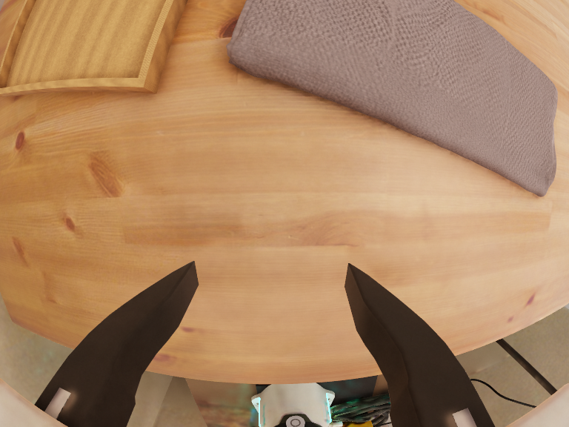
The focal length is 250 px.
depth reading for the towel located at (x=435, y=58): 16.7 cm
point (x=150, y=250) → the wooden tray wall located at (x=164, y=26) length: 20.6 cm
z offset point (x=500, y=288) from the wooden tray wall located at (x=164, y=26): 8.9 cm
